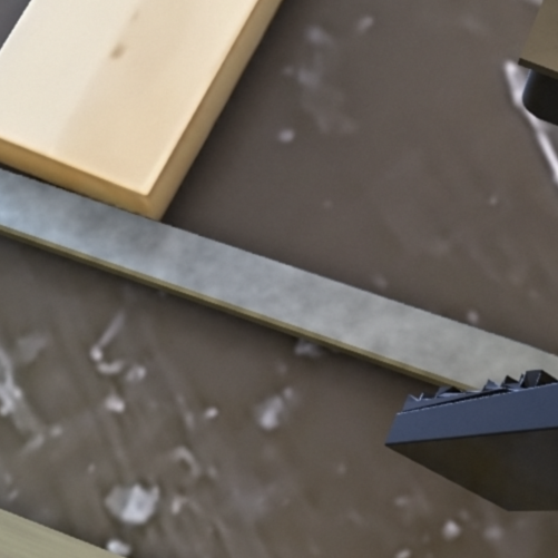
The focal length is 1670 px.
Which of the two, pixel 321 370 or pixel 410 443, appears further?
pixel 321 370

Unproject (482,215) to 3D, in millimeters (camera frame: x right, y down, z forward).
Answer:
(48, -15, 393)

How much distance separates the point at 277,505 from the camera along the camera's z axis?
1.219ft

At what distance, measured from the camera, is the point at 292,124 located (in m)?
0.410

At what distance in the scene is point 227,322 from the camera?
1.282ft

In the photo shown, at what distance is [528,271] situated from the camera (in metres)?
0.386

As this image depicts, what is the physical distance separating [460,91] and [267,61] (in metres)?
0.049

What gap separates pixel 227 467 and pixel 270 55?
107 millimetres

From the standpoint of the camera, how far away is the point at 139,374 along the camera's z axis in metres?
0.388

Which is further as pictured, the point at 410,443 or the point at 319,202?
the point at 319,202

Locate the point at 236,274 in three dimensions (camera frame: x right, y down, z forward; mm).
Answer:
(-10, -1, 389)

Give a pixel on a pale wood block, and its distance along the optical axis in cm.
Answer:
(174, 30), 40.5 cm

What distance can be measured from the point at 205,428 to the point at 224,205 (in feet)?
0.185

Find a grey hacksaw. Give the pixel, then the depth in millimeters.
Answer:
(36,205), 403 millimeters

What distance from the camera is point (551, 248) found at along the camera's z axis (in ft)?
1.273

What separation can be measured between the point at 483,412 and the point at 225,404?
0.120 meters

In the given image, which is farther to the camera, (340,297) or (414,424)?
(340,297)

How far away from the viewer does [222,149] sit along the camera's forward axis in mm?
409

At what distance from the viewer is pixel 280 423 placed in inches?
14.93
